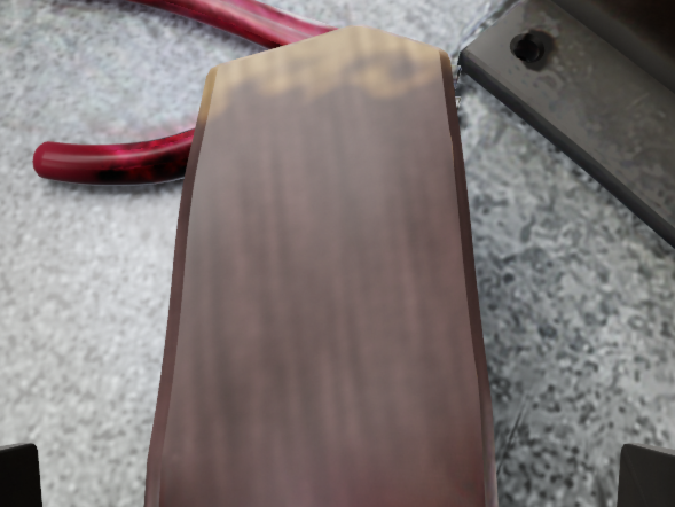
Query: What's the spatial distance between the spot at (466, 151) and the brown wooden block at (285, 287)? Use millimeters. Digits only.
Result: 119
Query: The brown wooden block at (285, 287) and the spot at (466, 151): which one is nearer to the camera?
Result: brown wooden block at (285, 287)
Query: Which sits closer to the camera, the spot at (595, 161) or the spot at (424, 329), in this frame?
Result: spot at (424, 329)
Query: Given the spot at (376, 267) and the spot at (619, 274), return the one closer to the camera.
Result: spot at (376, 267)
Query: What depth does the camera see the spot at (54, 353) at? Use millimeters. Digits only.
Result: 225
